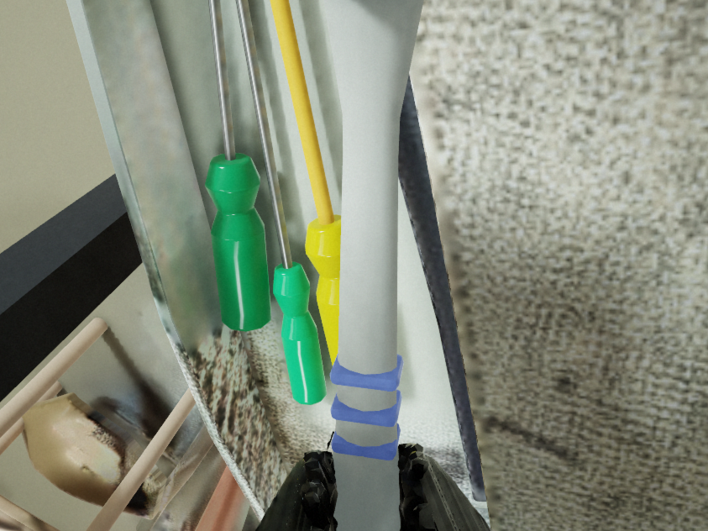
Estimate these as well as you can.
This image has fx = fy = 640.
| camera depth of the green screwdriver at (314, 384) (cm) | 29 |
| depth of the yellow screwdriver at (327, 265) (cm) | 25 |
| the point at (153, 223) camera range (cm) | 24 |
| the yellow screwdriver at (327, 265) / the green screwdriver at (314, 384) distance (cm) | 7 |
